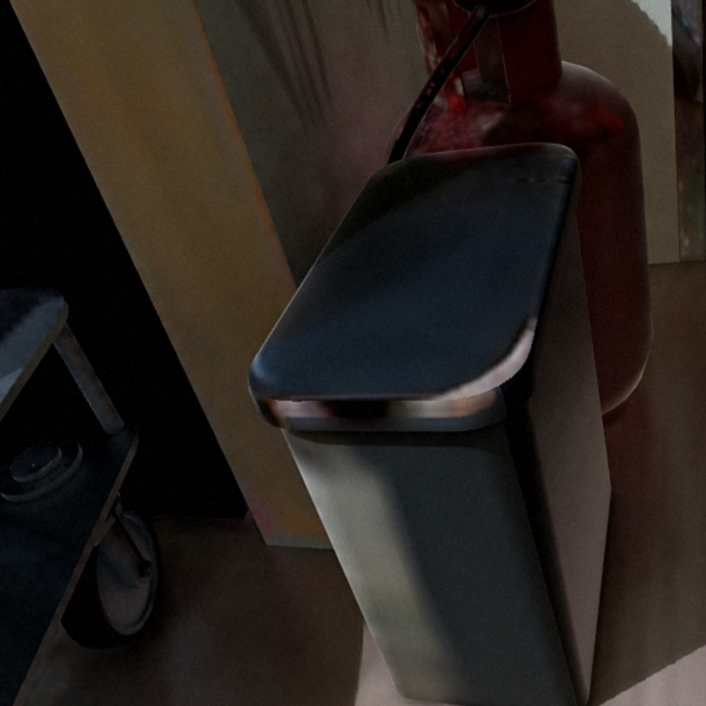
Estimate how far from the lens the spot at (x=34, y=354) is.
Answer: Around 74.6 centimeters
Tell me how much more distant the spot at (x=609, y=46) is than the black bin located at (x=417, y=414).
Answer: Around 62.7 centimeters
What is the direct line distance between the black bin located at (x=417, y=414) and the spot at (x=149, y=112)?
Answer: Around 37.1 centimeters
Looking at this photo, what's the depth of the spot at (x=79, y=429)?
Answer: Around 92.8 centimeters
If I'm looking through this camera, how far away is the spot at (x=149, y=112)?
Answer: Around 72.9 centimeters
If I'm looking through this camera, how far away is the spot at (x=215, y=481)?
Answer: Around 106.3 centimeters
At what distance from the camera does the spot at (x=552, y=272) appear?
Answer: Around 62.6 centimeters
Give me the depth of the spot at (x=584, y=86).
Answer: Around 88.7 centimeters
